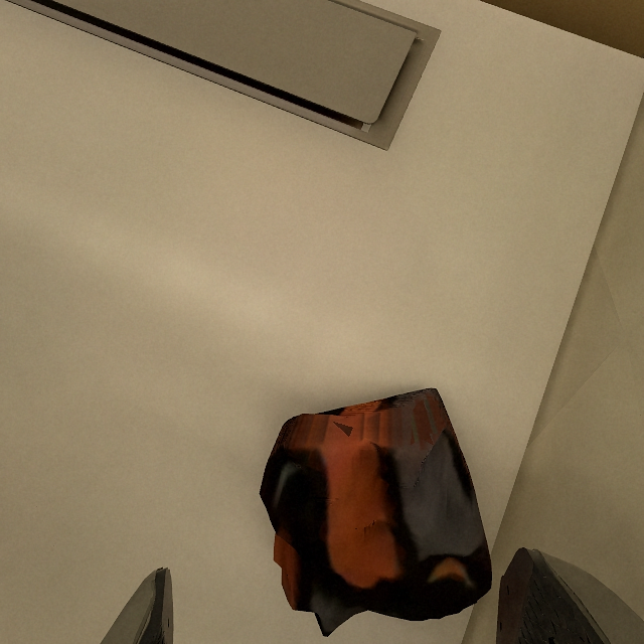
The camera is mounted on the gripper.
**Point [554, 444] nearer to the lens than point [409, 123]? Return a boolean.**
True

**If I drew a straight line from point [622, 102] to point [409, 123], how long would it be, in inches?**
Straight line: 7.8 inches.

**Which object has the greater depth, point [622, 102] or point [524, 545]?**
Looks like point [622, 102].

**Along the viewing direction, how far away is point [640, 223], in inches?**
Point [640, 223] sits about 8.5 inches away.

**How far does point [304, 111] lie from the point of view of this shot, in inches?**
Point [304, 111] sits about 9.9 inches away.

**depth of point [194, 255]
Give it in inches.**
Close to 9.2 inches.

